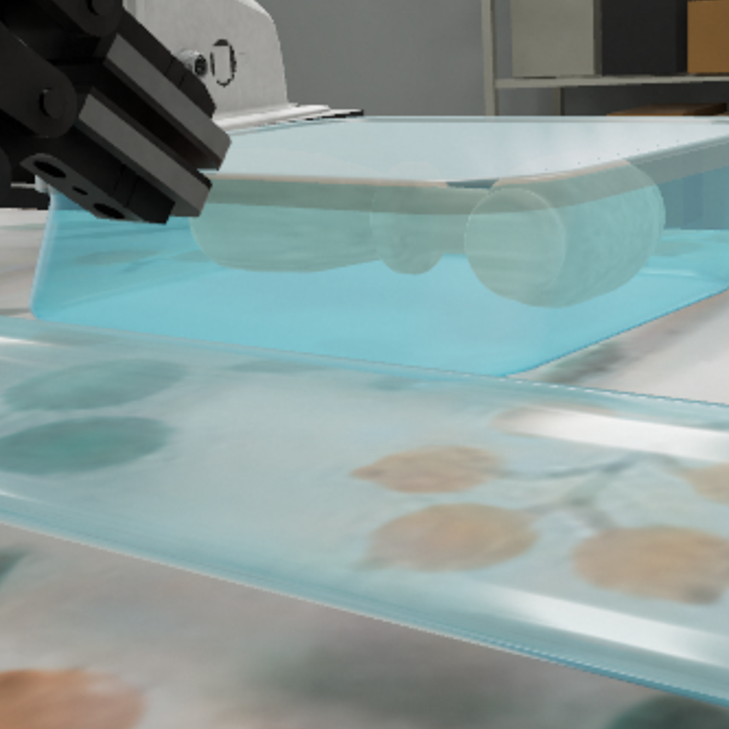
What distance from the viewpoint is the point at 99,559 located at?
0.18 m

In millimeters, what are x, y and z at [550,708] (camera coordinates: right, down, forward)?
(18, 33, 132)

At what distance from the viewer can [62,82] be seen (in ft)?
0.81

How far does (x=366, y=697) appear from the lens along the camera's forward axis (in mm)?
137

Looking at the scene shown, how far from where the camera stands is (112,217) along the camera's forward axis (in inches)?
10.85

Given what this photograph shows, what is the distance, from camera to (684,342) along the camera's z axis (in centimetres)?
26.8

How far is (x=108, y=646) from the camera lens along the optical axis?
152mm

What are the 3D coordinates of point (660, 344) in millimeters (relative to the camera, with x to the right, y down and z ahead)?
(56, -4, 268)

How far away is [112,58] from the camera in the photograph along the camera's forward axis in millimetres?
255

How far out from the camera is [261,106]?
751 mm

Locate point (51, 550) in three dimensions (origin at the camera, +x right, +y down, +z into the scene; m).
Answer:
(-0.040, 0.024, 0.181)

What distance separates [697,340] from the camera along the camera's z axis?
0.27 meters
